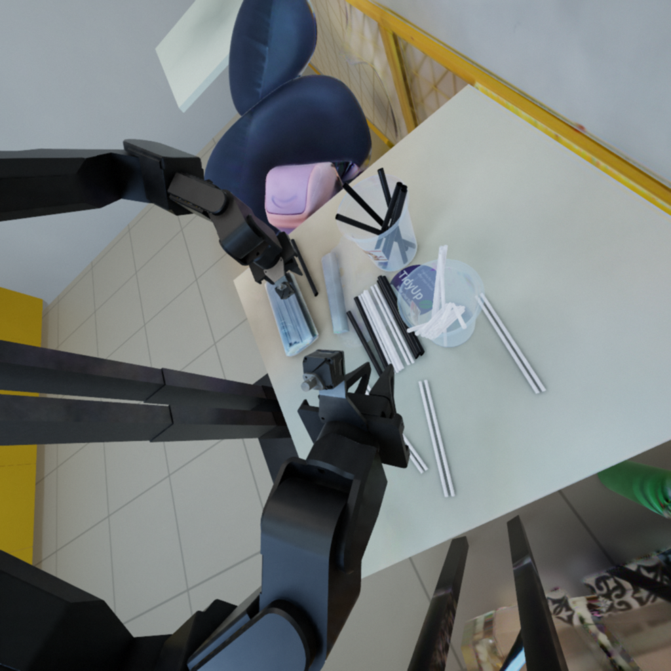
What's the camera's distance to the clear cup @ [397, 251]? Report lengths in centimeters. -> 60.3
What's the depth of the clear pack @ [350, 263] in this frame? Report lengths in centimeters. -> 73.9
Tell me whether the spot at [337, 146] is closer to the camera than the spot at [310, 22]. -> no
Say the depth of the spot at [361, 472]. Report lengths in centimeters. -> 22.8
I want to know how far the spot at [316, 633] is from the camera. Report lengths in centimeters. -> 19.9
